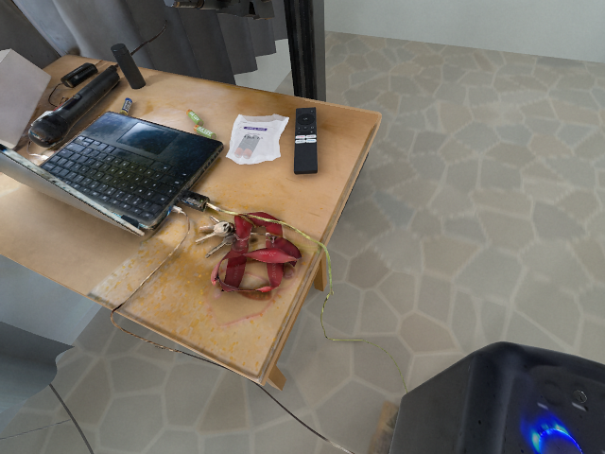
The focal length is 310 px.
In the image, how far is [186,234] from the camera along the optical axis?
45.9 centimetres

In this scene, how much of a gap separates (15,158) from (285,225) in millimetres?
296

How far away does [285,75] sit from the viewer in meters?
2.17

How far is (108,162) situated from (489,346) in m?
0.70

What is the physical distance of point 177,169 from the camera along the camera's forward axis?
53.1cm

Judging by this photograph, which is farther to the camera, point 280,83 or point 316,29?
point 280,83

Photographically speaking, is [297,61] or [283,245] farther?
[297,61]

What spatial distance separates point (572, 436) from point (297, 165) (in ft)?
1.65

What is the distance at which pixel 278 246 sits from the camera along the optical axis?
0.44 meters

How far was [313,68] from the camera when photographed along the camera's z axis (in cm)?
112.6

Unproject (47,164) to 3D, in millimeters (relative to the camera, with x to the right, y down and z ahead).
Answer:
(-467, -115, 567)

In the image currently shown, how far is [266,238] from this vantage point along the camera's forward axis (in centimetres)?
45.1

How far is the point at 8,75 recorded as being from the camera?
0.65m

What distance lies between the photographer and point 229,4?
570mm

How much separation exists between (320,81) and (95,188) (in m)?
0.95

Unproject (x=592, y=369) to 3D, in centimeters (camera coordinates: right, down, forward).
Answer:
(37.7, 18.5, 40.3)

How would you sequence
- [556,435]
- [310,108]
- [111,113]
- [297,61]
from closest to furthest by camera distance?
[556,435], [310,108], [111,113], [297,61]
